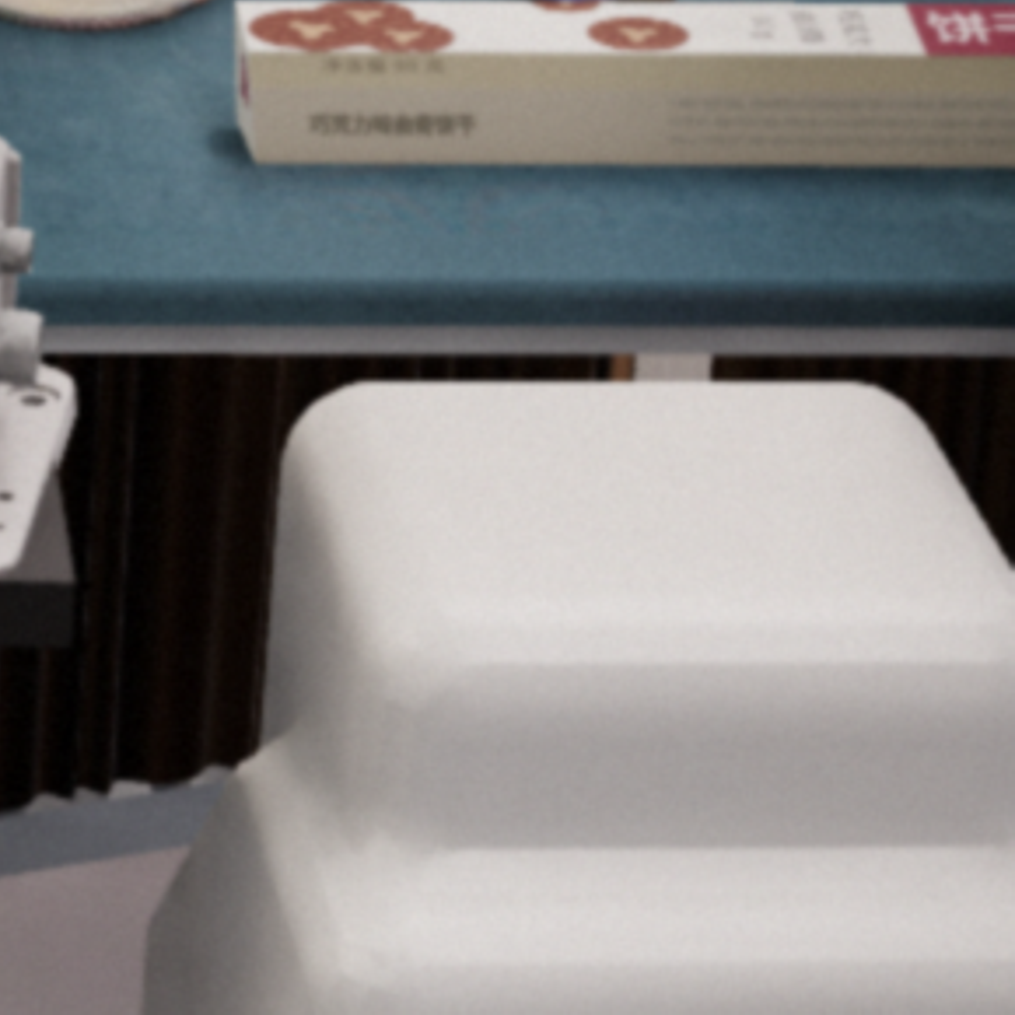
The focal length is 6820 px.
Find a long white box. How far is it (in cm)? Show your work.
Pixel: (789, 61)
Endpoints: (624, 163), (625, 3)
Apparent size = √((625 - 624)² + (163 - 3)²) = 160 px
Actual size ≈ 5.8 cm
Distance from the camera = focal length × actual size / apparent size = 6820 × 5.8 / 160 = 247.2 cm
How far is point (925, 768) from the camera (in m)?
1.985
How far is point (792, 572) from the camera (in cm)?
200.5
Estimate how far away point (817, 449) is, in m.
2.090
